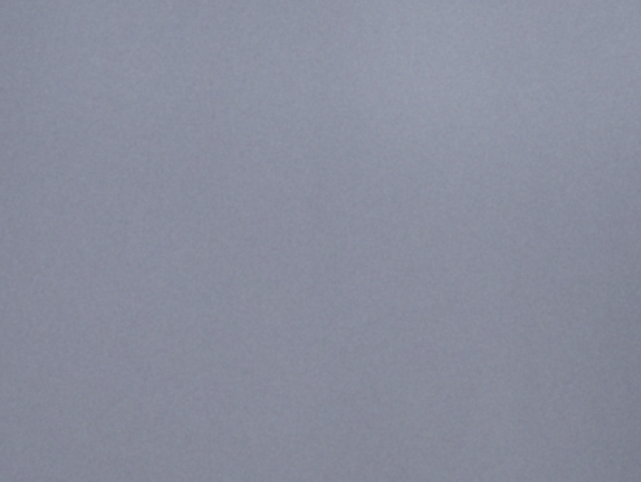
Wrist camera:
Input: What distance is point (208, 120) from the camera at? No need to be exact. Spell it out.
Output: Five centimetres
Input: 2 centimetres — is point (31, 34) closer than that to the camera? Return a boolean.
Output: False
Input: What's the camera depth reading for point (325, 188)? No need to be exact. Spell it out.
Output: Six centimetres
